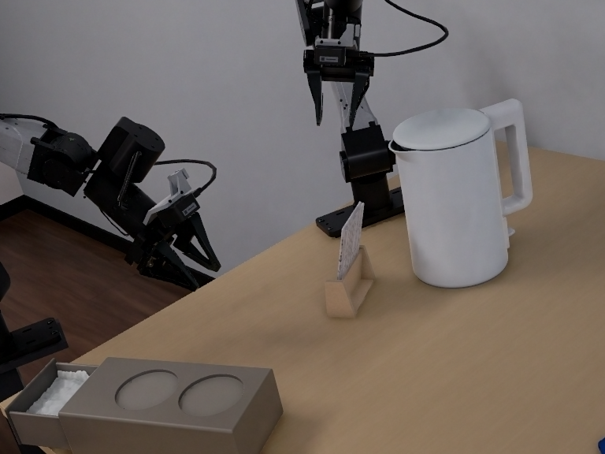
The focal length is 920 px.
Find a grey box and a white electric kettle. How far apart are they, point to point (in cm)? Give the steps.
Grey box: at (104, 423), depth ≈ 110.1 cm
White electric kettle: at (455, 243), depth ≈ 129.3 cm
Gap across the image ≈ 50.0 cm
Depth gap = 129.3 - 110.1 = 19.2 cm
Straight-line distance = sqrt(gap across the image^2 + depth gap^2) = sqrt(50.0^2 + 19.2^2) = 53.6 cm
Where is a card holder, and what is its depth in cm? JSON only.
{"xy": [346, 292], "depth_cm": 129.7}
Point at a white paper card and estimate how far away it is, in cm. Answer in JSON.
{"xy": [347, 254], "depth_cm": 131.0}
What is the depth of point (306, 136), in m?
2.253
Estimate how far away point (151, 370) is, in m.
1.170
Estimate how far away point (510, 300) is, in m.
1.274
